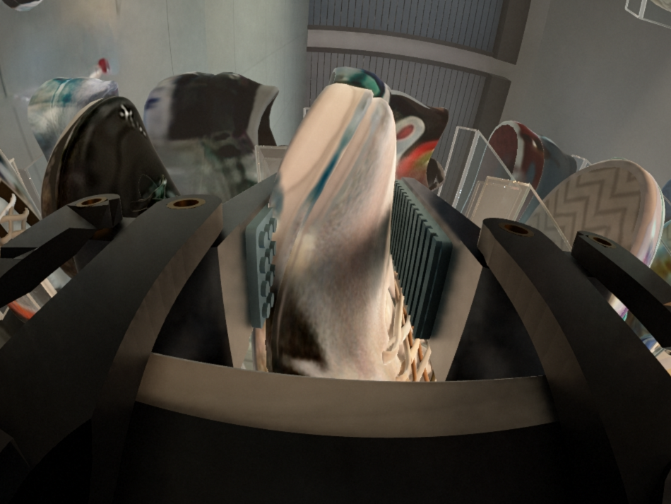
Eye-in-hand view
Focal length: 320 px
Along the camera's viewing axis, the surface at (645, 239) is eleven centimetres out.
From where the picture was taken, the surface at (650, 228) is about eleven centimetres away.
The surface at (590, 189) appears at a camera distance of fifteen centimetres.
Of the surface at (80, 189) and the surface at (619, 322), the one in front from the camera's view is the surface at (619, 322).
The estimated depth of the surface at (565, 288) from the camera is three centimetres.
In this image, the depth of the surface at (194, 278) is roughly four centimetres.
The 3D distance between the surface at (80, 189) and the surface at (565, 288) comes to twenty centimetres.
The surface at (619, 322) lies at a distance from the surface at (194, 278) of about five centimetres.
